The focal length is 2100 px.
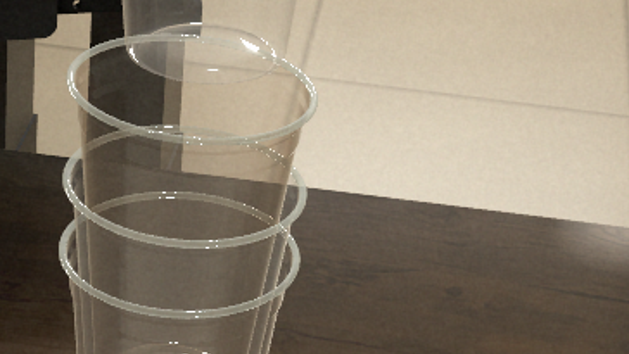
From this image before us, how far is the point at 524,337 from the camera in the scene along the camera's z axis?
884mm

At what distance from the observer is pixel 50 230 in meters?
0.93

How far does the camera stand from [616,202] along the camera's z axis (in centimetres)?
258.0

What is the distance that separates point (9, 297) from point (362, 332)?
0.15m

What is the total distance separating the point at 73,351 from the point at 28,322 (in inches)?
1.10

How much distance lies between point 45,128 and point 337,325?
1.78m

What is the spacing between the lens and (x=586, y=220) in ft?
8.32

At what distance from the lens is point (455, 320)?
2.925ft

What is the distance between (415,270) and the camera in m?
0.93

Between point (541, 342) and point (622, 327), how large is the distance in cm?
4.0

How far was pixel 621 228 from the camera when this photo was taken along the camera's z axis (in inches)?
38.34

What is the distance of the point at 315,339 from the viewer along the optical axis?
2.853 ft

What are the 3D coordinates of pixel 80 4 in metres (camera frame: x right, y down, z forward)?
(-0.099, -0.073, 0.893)

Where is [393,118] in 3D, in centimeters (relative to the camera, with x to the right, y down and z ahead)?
(10.2, -7.7, 273.4)

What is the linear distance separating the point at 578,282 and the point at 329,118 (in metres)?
1.80

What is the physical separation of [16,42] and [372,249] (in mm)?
397

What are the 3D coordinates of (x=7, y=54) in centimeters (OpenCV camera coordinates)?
(-18.0, -7.2, 123.9)

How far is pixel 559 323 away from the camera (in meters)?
0.90
